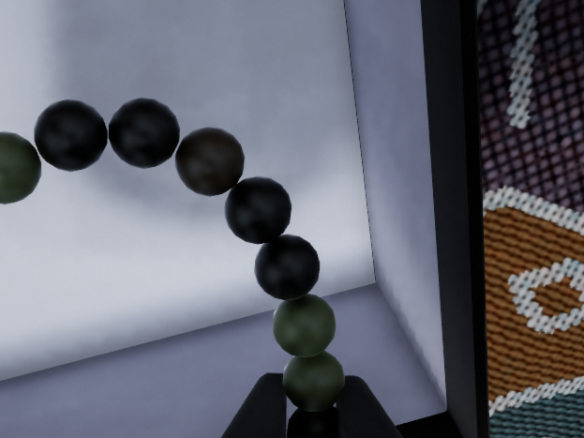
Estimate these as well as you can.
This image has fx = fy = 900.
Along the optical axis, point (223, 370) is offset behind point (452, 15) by 7 cm.
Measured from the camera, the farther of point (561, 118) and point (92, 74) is point (561, 118).
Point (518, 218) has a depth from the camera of 21 cm.
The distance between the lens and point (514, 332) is 22 cm.
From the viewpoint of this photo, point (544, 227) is 21 cm away.
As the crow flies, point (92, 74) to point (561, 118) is 10 cm.
